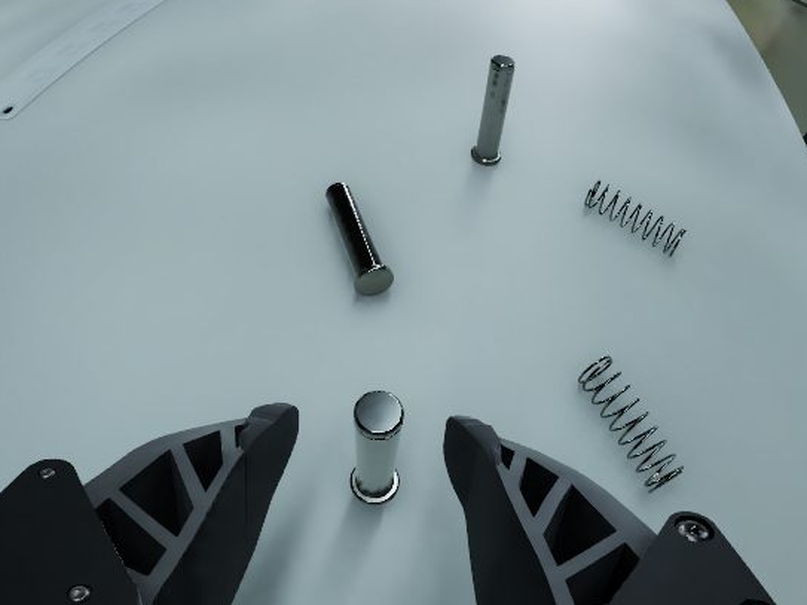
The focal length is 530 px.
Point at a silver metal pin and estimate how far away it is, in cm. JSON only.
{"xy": [379, 480], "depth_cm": 14.6}
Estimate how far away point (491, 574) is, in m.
0.076
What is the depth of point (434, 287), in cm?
21.5
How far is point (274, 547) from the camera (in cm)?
15.4
